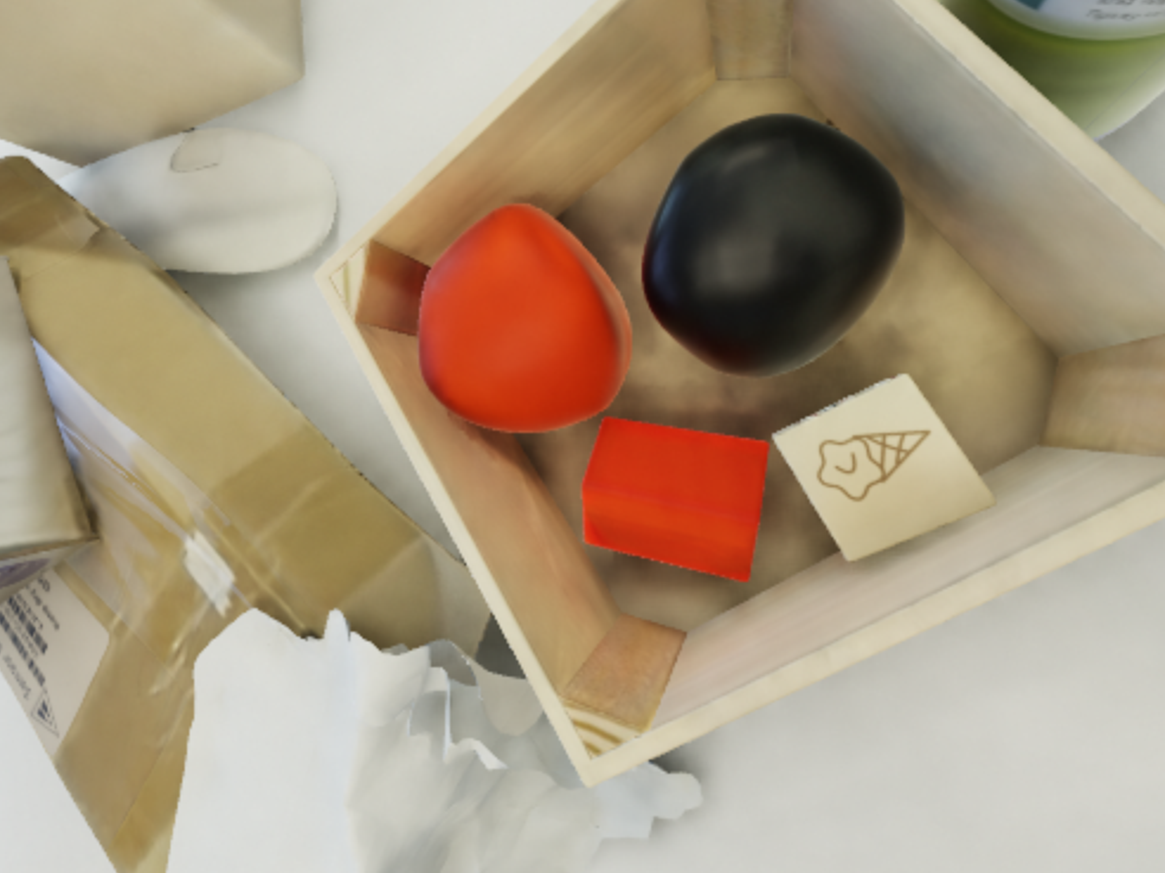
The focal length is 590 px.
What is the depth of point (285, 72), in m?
0.234
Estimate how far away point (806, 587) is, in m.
0.138
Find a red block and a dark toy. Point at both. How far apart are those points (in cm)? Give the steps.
Red block: at (694, 509), depth ≈ 13.4 cm
Dark toy: at (799, 218), depth ≈ 11.6 cm
Difference in the image plane ≈ 6.3 cm
Depth difference = 13.4 - 11.6 = 1.8 cm
Distance = √(difference in the image plane² + depth difference²) = √(6.3² + 1.8²) = 6.6 cm
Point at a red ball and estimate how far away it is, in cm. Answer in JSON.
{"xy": [555, 334], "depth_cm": 13.6}
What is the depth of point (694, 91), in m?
0.168
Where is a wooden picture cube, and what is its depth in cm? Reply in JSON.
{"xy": [891, 438], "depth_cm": 12.2}
